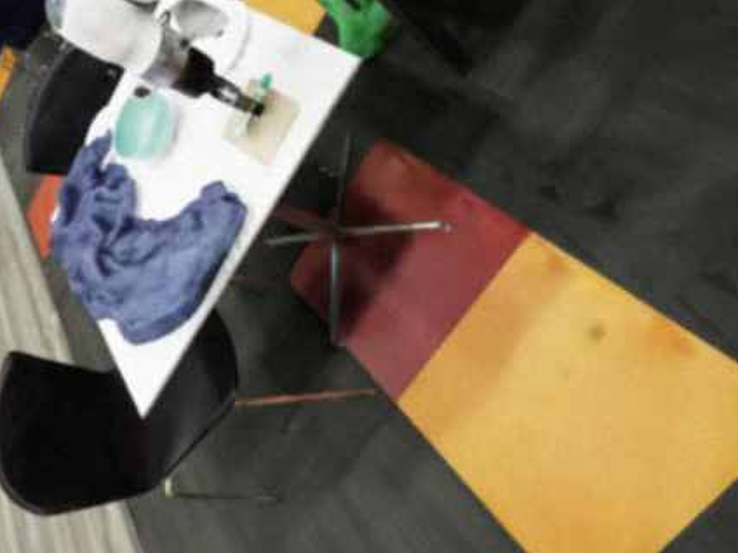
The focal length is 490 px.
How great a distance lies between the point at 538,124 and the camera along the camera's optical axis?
4.411 feet

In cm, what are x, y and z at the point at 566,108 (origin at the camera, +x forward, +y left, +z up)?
(131.1, -50.1, 43.6)

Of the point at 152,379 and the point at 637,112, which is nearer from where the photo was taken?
the point at 152,379

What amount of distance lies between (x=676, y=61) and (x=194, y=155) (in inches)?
43.82

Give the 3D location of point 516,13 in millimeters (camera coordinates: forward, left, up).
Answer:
(1433, -416, 762)

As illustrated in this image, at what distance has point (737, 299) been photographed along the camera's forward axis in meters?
1.069

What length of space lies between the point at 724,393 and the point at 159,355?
1.100 meters

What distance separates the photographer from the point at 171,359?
35.08 inches

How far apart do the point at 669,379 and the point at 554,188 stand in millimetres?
499

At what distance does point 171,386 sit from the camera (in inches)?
52.97

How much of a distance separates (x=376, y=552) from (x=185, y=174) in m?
1.123

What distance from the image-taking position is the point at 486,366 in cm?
131.8

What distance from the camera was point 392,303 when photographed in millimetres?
1500

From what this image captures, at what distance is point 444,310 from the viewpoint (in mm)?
1405

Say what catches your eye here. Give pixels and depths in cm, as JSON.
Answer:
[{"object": "chair", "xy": [79, 426], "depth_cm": 123.5}, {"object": "dark blue cloth", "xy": [181, 259], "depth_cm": 80.4}, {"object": "brown paper", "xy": [261, 138], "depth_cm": 85.0}, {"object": "teal bowl", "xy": [143, 131], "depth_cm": 107.9}]

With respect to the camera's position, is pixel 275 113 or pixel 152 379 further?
pixel 152 379

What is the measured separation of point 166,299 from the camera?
84.3cm

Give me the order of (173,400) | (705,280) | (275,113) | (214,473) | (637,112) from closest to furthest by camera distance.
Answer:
(275,113) → (705,280) → (637,112) → (173,400) → (214,473)
